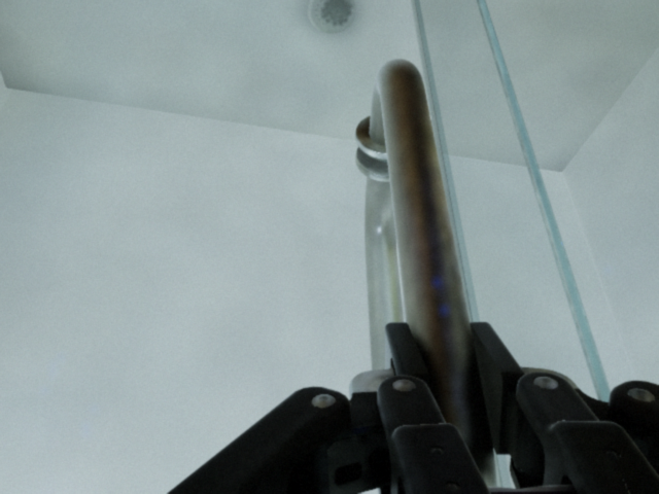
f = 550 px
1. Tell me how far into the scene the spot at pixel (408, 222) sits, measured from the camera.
18.0 centimeters
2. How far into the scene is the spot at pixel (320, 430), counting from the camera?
11.0 centimeters
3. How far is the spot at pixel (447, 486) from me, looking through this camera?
8.6 centimeters
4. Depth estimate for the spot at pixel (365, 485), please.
12.0 centimeters
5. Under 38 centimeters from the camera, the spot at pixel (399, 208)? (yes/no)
Yes
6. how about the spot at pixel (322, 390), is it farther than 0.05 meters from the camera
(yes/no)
Yes
